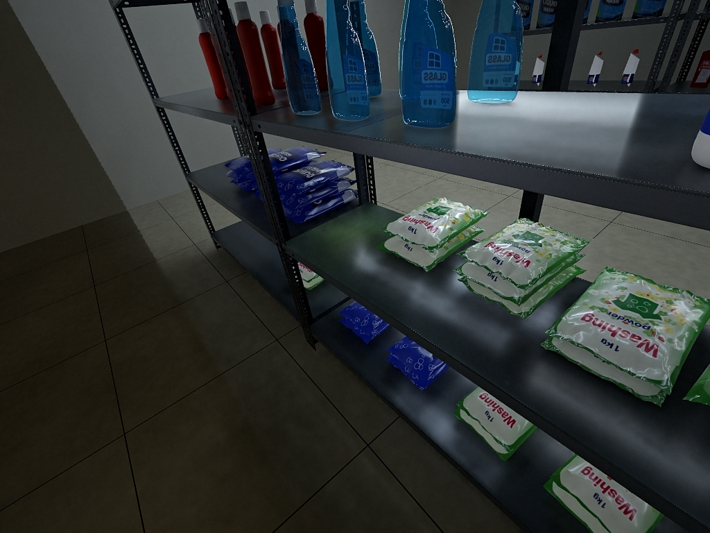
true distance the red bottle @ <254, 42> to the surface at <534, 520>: 1331 mm
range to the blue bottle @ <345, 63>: 585 mm
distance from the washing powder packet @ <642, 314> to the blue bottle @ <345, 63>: 676 mm
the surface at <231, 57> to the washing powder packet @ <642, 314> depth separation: 185 mm
